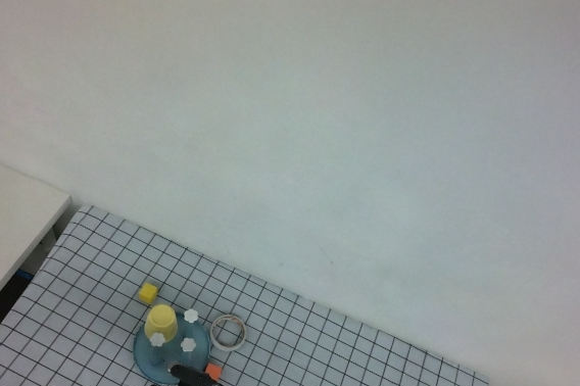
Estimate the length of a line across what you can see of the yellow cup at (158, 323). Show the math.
True span: about 7.1 cm
Endpoints: (145, 323), (176, 323)
Span in the image = 176 - 145 = 31 px
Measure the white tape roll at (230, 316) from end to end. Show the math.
True span: about 9.4 cm
Endpoints: (228, 314), (228, 351)
Span in the image = 351 - 314 = 37 px
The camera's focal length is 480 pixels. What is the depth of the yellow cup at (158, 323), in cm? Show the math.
Depth = focal length * true span / span in the image = 480 * 7.1 / 31 = 109.9 cm
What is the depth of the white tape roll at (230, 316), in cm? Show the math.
Depth = focal length * true span / span in the image = 480 * 9.4 / 37 = 121.9 cm
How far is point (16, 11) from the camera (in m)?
0.883
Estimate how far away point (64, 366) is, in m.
1.103
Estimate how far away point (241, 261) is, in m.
1.296
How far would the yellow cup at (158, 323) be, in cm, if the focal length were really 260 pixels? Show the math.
Depth = focal length * true span / span in the image = 260 * 7.1 / 31 = 59.5 cm
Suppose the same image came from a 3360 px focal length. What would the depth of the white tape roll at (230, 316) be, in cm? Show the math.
Depth = focal length * true span / span in the image = 3360 * 9.4 / 37 = 853.6 cm
